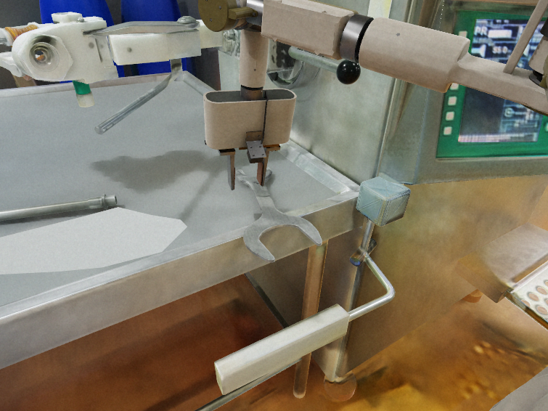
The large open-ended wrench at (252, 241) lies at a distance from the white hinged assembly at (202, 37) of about 54.5 cm.
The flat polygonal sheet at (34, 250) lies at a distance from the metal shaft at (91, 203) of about 13.1 cm.
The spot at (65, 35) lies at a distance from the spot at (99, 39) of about 6.7 cm.
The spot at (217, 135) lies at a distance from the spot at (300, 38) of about 21.7 cm.
